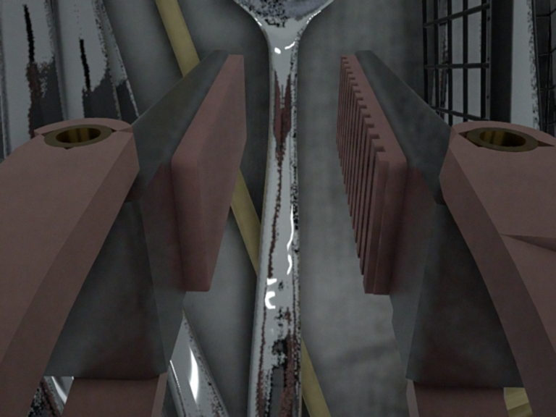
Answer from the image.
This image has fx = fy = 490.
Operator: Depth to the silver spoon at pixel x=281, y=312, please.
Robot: It's about 13.4 centimeters away.
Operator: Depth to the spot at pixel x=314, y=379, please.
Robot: It's about 14.8 centimeters away.
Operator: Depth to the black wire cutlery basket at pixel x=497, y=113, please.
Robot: It's about 9.2 centimeters away.
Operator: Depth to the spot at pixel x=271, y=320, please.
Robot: It's about 13.4 centimeters away.
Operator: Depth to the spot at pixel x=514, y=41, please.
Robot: It's about 13.4 centimeters away.
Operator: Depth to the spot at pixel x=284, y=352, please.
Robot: It's about 13.9 centimeters away.
